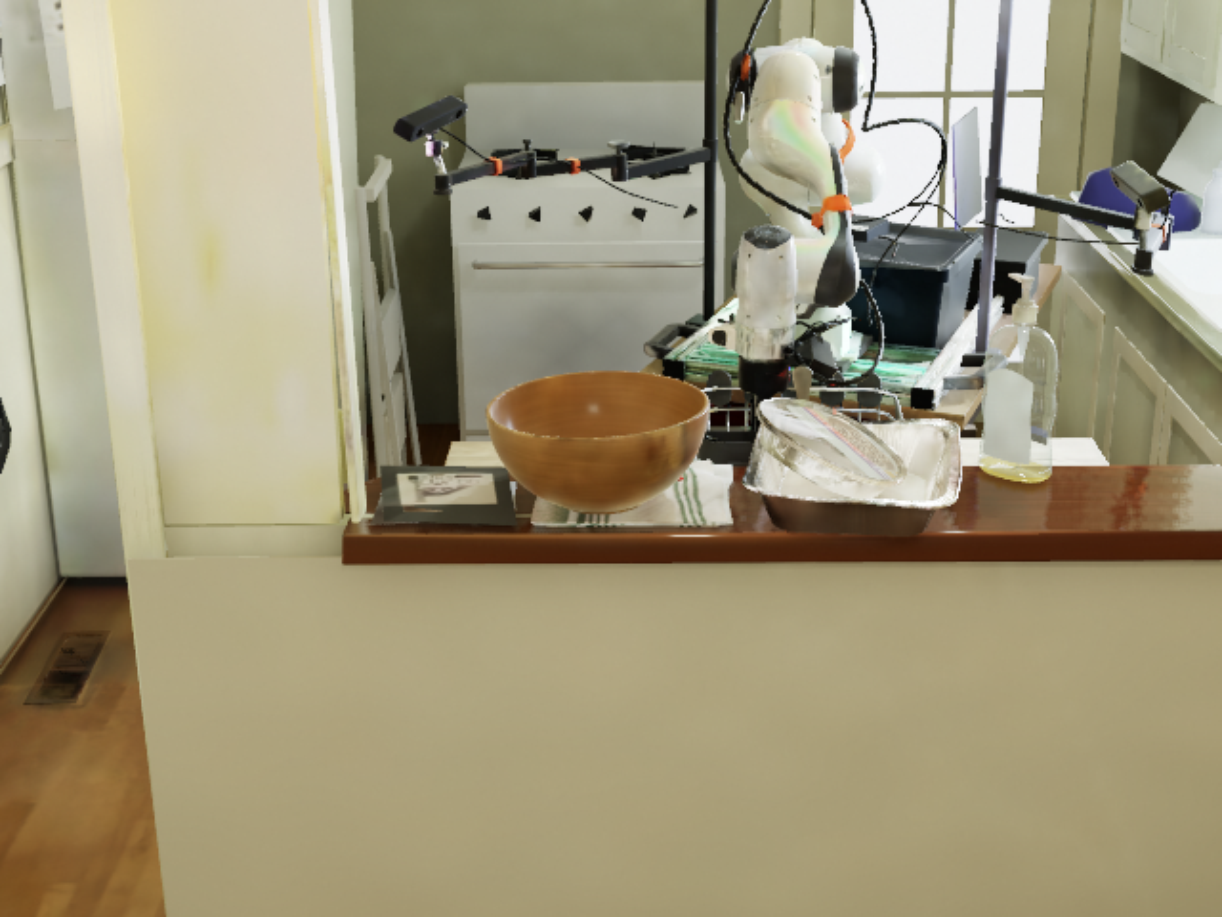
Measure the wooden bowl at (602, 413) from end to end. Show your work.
Actual size ≈ 25.8 cm
Endpoints: (492, 442), (702, 442)
Apparent size = 702 - 492 = 210 px
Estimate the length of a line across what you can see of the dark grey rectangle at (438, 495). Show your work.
Actual size ≈ 17.1 cm
Endpoints: (381, 495), (515, 495)
Apparent size = 515 - 381 = 134 px
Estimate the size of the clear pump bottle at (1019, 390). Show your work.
Actual size ≈ 20.8 cm
Endpoints: (1014, 480), (1023, 323)
Apparent size = sqrt((1023 - 1014)^2 + (480 - 323)^2) = 157 px
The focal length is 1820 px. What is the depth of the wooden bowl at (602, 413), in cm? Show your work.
Depth = focal length * actual size / apparent size = 1820 * 25.8 / 210 = 223.6 cm
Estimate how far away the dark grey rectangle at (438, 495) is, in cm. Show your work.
Depth = focal length * actual size / apparent size = 1820 * 17.1 / 134 = 232.3 cm
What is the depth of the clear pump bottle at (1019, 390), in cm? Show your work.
Depth = focal length * actual size / apparent size = 1820 * 20.8 / 157 = 241.1 cm
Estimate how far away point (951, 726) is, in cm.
236.2
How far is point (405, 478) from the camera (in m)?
2.365
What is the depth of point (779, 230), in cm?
258.0
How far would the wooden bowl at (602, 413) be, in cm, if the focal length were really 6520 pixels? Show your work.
Depth = focal length * actual size / apparent size = 6520 * 25.8 / 210 = 801.0 cm
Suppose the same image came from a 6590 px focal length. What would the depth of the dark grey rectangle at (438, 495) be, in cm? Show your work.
Depth = focal length * actual size / apparent size = 6590 * 17.1 / 134 = 841.0 cm
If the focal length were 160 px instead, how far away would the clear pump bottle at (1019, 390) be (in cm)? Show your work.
Depth = focal length * actual size / apparent size = 160 * 20.8 / 157 = 21.2 cm
